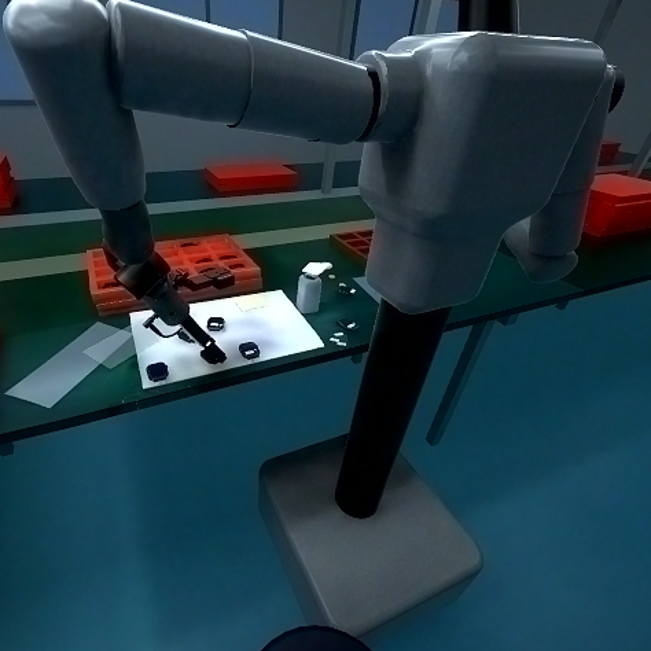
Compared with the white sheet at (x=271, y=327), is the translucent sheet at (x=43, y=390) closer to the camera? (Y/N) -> Y
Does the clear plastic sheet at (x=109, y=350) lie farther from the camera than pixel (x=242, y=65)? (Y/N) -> Y
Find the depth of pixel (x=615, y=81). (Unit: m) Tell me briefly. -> Estimated at 0.682 m.
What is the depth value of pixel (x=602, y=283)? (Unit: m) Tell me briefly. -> Estimated at 1.393 m.
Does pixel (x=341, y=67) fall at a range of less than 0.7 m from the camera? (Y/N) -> Y
